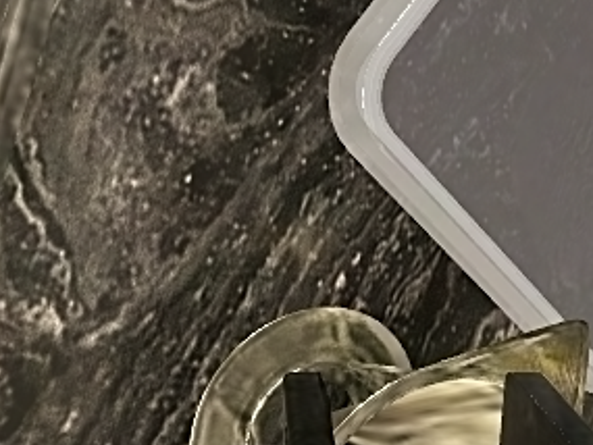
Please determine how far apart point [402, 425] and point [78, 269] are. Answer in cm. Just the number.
12.6
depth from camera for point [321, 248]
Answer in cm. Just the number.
32.8
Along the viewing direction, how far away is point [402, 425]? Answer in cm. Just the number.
31.7
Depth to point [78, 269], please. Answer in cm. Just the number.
28.7
